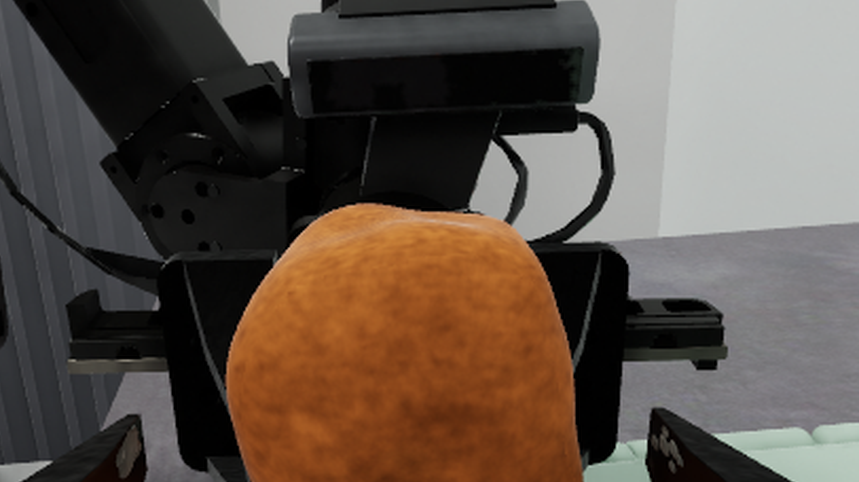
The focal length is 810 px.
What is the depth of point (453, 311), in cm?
10.8
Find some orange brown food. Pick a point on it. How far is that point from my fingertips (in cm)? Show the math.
Where the fingertips would meet: at (396, 448), depth ≈ 12.5 cm
Orange brown food: at (411, 478), depth ≈ 10.9 cm
Ahead = object depth - fingertip depth = 10.9 - 12.5 = -1.6 cm
Right of the fingertips ≈ 0.2 cm
Down from the fingertips ≈ -0.1 cm
Distance = √(ahead² + right² + down²) = √((-1.6)² + 0.2² + (-0.1)²) = 1.6 cm
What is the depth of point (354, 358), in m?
0.11
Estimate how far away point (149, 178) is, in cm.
31.2
